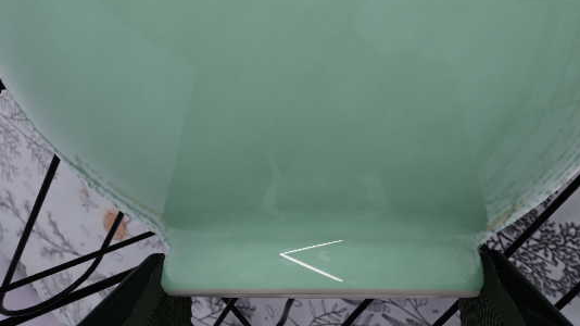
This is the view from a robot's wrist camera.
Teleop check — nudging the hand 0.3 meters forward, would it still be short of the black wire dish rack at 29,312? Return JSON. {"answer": false}
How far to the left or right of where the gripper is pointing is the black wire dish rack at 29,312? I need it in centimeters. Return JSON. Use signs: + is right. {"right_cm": -14.8}
